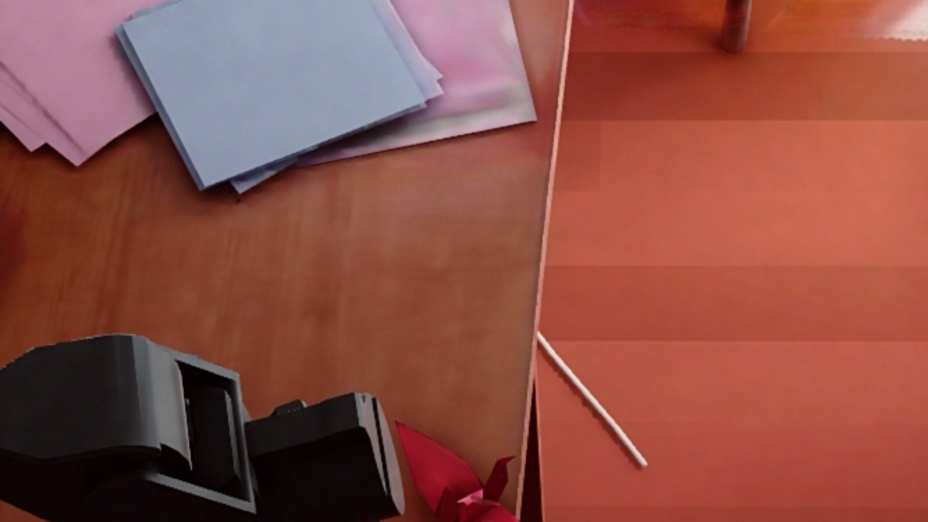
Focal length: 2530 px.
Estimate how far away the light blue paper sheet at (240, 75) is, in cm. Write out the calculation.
Physical size ~ 14.7 cm
Edges: (162, 105), (379, 22)
Size in pixels = sqrt((379 - 162)**2 + (105 - 22)**2) = 232 px
Distance = focal length * physical size / size in pixels = 2530 * 14.7 / 232 = 160.3 cm
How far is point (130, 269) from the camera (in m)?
1.52
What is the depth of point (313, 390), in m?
1.47
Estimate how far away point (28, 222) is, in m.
1.55
